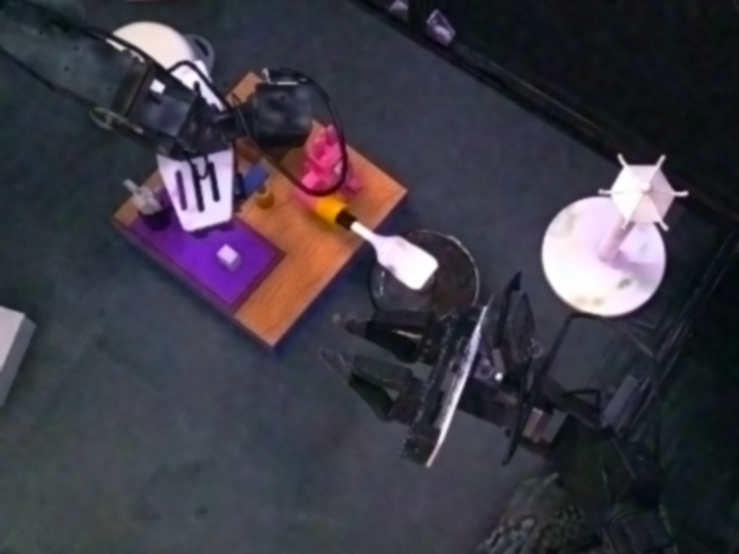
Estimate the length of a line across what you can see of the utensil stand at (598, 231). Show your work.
True span ≈ 13.0 cm
Opposite edges: (555, 218), (665, 253)
Span in the image = √((665 − 555)² + (253 − 218)²) = 115 px
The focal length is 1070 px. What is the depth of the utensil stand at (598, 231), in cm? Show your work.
Depth = focal length × true span ÷ span in the image = 1070 × 13.0 ÷ 115 = 121.0 cm
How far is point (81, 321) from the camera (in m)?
1.126
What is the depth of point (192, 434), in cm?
111.0
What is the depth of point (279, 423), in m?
1.122
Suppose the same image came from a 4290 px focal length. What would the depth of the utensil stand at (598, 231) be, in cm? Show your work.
Depth = focal length × true span ÷ span in the image = 4290 × 13.0 ÷ 115 = 485.0 cm
